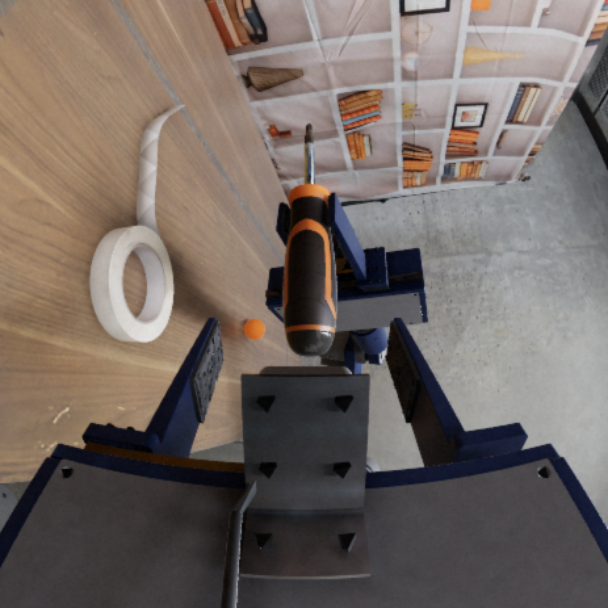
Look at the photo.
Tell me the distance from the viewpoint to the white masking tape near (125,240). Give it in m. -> Estimated at 0.304 meters.
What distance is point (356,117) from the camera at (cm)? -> 82.8 centimeters from the camera.
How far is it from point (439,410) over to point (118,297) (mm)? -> Close to 278 millimeters.
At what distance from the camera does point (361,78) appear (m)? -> Point (361,78) sits about 0.685 meters away.
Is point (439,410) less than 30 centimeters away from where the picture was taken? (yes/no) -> yes
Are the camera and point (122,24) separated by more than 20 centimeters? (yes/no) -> yes
